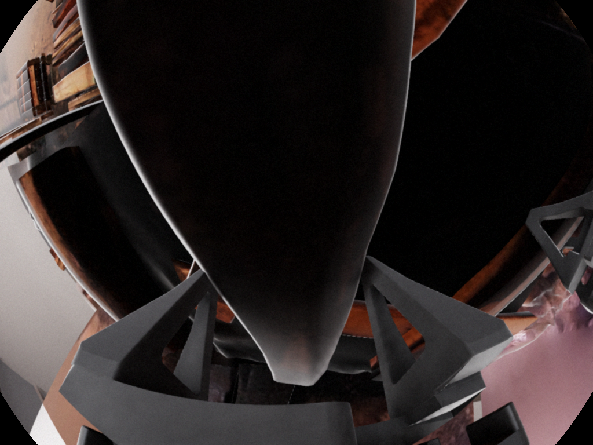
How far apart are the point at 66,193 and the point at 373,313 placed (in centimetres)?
33.1

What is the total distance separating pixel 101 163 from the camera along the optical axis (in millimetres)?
215

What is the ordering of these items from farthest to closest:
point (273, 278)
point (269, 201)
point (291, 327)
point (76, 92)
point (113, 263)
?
point (76, 92), point (113, 263), point (291, 327), point (273, 278), point (269, 201)

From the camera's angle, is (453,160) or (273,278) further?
(453,160)

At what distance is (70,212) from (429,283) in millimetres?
413

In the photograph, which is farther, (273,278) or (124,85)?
(273,278)

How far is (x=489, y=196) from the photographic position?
0.462 feet

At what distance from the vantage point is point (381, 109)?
52 mm

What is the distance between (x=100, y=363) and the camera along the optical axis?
0.035m

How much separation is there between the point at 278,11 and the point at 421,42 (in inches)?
3.28

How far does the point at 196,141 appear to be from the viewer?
1.96 inches

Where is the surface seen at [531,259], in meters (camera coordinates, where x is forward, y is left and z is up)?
(0.121, -0.191, -0.030)

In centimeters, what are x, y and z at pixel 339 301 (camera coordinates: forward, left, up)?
(10.9, -2.1, -3.8)

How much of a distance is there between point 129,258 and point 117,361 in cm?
32.3

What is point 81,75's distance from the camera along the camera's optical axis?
547mm

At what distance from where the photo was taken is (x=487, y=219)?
152mm

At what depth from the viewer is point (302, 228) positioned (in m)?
0.068
